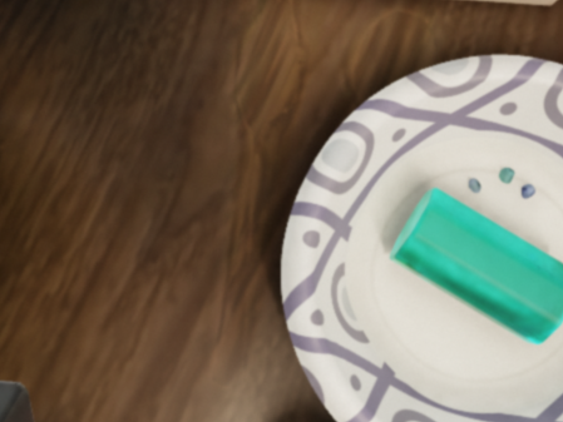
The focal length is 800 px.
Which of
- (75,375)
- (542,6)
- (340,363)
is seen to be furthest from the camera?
(542,6)

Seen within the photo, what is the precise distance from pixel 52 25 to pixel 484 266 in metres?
0.184

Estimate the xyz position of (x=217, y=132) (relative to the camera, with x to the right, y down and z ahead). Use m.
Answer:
(-0.024, -0.030, 0.305)

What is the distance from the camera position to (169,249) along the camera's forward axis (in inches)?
11.82

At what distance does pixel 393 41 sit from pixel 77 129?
126 mm

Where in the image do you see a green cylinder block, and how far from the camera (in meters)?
(498, 256), 0.275 meters

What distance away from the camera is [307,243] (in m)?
0.265

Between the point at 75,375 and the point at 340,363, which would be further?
the point at 75,375

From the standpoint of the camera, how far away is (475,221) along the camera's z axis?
0.280 m

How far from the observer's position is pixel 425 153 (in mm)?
302

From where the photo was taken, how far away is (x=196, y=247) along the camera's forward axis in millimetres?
301

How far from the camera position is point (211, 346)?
29.8 centimetres

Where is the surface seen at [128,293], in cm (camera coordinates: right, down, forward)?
(-5.7, 3.1, 29.8)

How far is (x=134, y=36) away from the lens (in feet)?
1.009

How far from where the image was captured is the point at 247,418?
0.296 m

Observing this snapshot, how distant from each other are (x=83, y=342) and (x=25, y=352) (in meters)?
0.021

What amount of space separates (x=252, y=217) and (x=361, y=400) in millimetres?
80

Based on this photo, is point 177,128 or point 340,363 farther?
point 177,128
